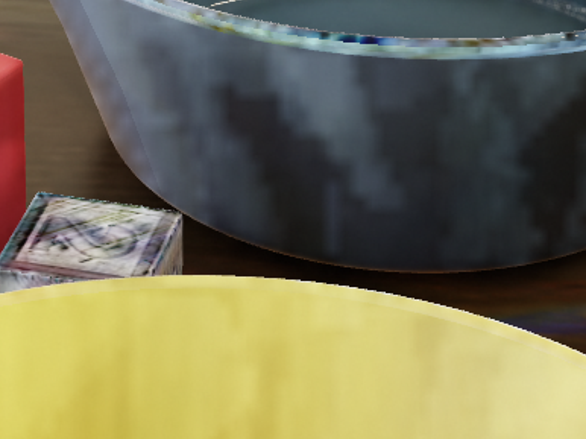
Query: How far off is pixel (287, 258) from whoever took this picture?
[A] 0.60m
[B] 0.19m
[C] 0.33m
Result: A
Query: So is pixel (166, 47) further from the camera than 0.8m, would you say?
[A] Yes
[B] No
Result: B
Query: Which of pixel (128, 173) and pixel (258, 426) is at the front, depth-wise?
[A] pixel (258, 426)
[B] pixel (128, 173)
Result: A
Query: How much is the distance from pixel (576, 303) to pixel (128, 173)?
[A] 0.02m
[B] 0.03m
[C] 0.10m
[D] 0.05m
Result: C
